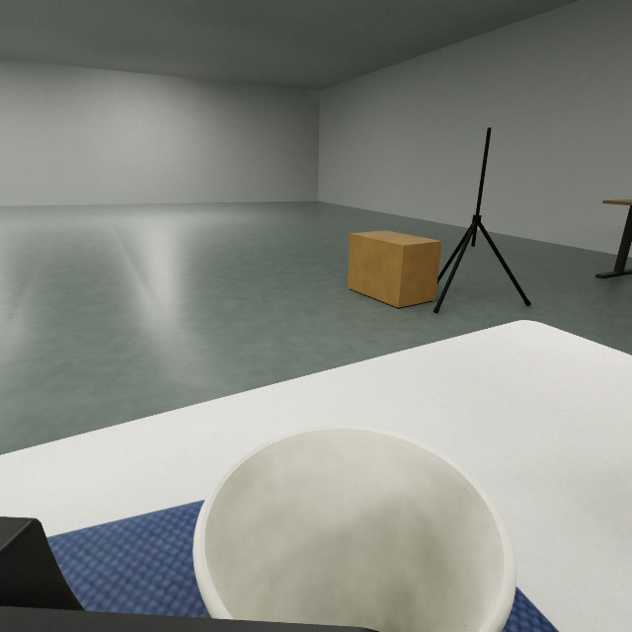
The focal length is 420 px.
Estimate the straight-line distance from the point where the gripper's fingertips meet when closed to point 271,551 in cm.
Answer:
3.0

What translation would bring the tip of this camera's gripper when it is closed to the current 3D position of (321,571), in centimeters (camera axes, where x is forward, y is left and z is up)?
(2.3, 0.6, 0.2)

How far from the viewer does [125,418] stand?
5.662 feet

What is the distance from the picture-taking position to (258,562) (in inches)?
5.42

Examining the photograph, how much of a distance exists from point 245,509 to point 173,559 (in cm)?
12.8

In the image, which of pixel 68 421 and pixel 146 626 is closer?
pixel 146 626

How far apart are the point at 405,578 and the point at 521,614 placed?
0.321 ft

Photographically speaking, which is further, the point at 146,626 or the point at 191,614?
the point at 191,614

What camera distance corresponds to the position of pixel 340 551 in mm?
156

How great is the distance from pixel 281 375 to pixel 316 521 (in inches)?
77.49

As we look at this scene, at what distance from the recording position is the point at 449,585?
0.128 meters

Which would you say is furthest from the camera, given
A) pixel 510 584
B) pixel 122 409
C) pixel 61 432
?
pixel 122 409

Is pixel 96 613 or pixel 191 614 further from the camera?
pixel 191 614

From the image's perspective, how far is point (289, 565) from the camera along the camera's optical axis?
0.150m

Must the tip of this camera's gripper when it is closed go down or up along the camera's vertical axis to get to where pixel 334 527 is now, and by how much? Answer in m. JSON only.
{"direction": "up", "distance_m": 0.020}

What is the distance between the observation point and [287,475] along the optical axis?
0.465 feet

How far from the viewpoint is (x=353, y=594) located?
0.524 ft

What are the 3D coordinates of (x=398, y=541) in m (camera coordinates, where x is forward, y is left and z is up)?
(0.146, -0.028, -0.078)

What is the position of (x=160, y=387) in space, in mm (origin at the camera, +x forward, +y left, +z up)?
(1967, 720, -332)

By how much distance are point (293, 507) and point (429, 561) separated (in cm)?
4.7

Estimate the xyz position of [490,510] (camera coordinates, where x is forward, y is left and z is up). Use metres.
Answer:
(0.111, -0.045, -0.051)

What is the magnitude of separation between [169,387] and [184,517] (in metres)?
1.834

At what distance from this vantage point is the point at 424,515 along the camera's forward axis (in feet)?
0.450

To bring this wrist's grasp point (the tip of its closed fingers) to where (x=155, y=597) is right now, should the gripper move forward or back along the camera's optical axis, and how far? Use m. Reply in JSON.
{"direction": "forward", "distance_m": 0.069}

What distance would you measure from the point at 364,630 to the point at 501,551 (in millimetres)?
84

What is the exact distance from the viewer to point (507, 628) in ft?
0.634

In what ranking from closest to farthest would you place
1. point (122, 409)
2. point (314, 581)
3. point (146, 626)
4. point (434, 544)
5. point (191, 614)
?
point (146, 626)
point (434, 544)
point (314, 581)
point (191, 614)
point (122, 409)
